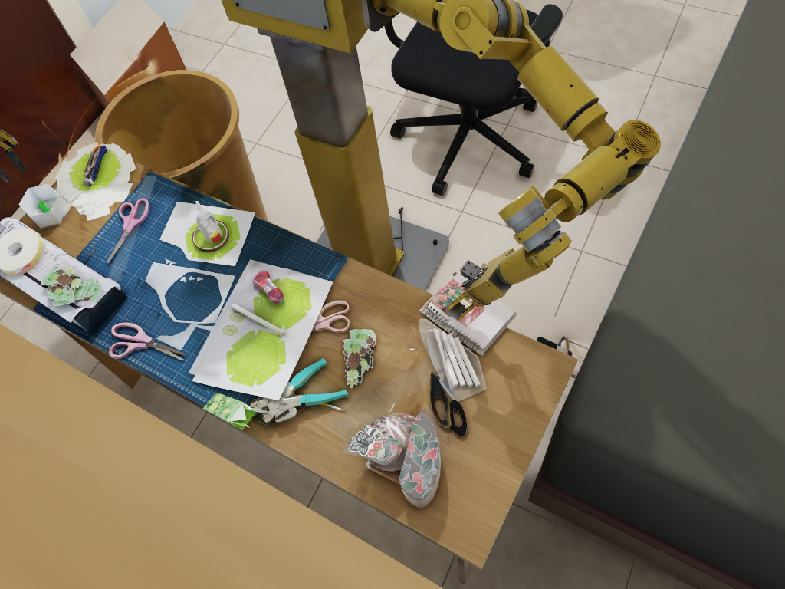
Q: Judging by the image, how wide do you think the clear plastic bag at 441,346 is?
A: About 8 cm
Q: What's the biggest dimension of the clear plastic bag at 441,346?
A: About 16 cm
Q: Now find how far the green hexagon paper sheet at 182,212 is from the office chair at 487,87.
A: About 104 cm
